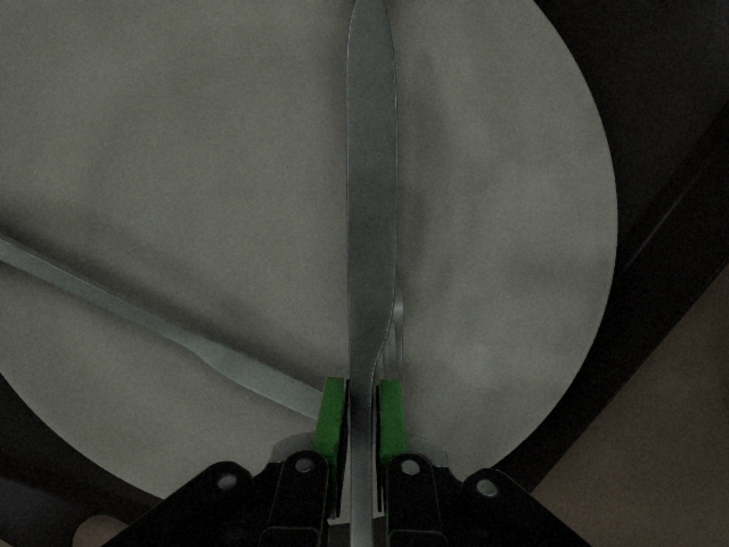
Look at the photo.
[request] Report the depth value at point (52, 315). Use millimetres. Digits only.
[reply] 185
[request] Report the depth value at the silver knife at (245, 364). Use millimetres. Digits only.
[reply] 183
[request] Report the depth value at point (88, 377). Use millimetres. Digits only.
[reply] 195
